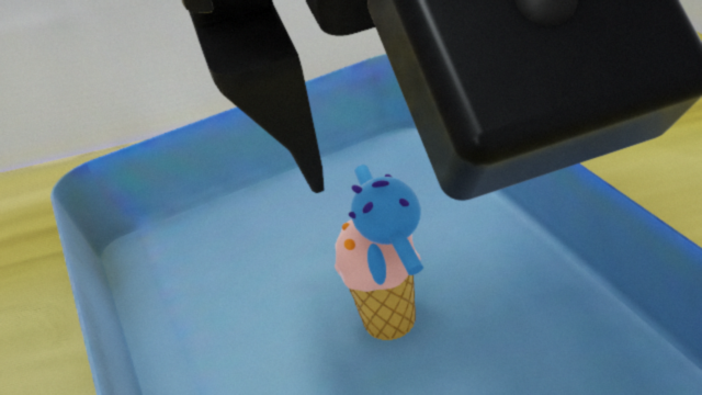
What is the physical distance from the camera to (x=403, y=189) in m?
0.268

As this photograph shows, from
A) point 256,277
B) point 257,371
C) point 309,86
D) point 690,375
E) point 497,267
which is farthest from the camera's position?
point 309,86

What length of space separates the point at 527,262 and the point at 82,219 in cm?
20.0

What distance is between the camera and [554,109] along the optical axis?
0.115 m

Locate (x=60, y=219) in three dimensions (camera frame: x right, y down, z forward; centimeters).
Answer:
(-12.1, 0.9, 33.6)

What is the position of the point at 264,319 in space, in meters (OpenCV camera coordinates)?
(-0.034, 0.049, 0.321)

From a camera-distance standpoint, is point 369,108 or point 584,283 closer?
point 584,283

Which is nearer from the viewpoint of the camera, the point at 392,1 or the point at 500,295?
the point at 392,1

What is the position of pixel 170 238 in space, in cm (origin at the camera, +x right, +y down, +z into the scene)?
(-8.5, 1.9, 37.9)

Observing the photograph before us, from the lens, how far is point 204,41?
0.633 ft

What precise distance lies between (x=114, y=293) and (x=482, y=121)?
27.3cm

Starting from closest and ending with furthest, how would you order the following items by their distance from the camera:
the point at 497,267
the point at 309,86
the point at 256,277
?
the point at 497,267
the point at 256,277
the point at 309,86

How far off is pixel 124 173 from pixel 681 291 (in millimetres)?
246

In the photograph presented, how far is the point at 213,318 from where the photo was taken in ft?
1.073

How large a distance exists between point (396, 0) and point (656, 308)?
196mm

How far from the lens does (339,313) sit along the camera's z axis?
316 millimetres

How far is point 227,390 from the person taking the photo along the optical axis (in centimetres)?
29.4

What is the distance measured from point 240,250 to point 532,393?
0.491 feet

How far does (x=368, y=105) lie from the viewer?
0.412 metres

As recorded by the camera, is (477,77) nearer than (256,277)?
Yes

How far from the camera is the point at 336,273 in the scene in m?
0.336

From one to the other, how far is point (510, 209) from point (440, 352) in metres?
0.086

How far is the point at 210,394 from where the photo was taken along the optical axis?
0.964 feet
